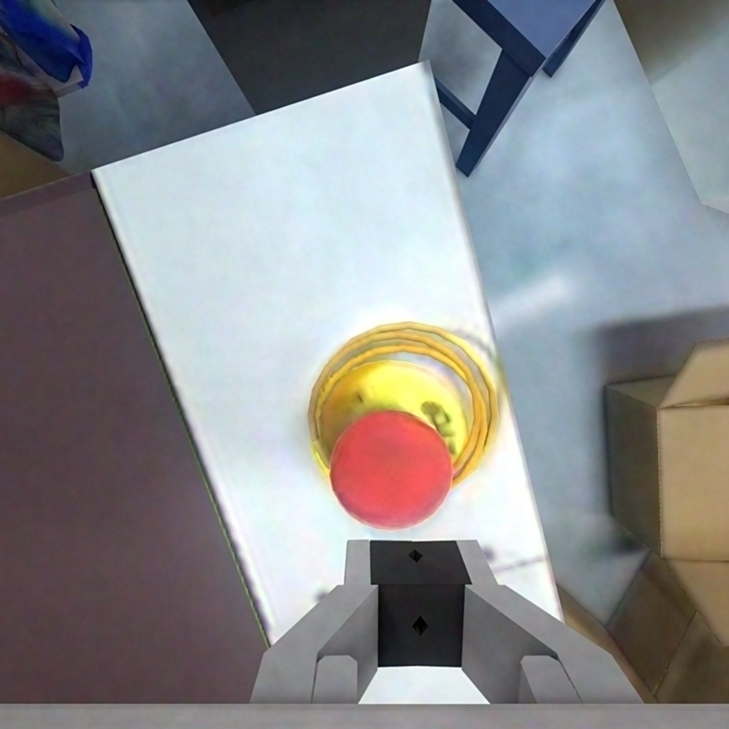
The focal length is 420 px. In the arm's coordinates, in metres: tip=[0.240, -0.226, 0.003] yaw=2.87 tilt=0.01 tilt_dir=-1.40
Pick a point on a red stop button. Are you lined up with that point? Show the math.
Red stop button: pixel (381, 452)
Spot straight below the gripper: (395, 479)
Offset right in the image ~ -0.005 m
Offset up in the image ~ 0.010 m
Image right, in the arm's axes = (cos(yaw), sin(yaw)) = (cos(2.87), sin(2.87)) = (-0.963, 0.268)
Image up, in the arm's axes = (-sin(yaw), cos(yaw)) = (-0.268, -0.963)
Move = offset right * image right + offset up * image up = -0.005 * (-0.963, 0.268) + 0.010 * (-0.268, -0.963) = (0.002, -0.011) m
New position = tip + move = (0.240, -0.226) + (0.002, -0.011) = (0.242, -0.237) m
Length of the move = sqrt(0.002**2 + (-0.011)**2) = 0.011 m
Lined up (within 0.02 m)? 0.011 < 0.02, so yes
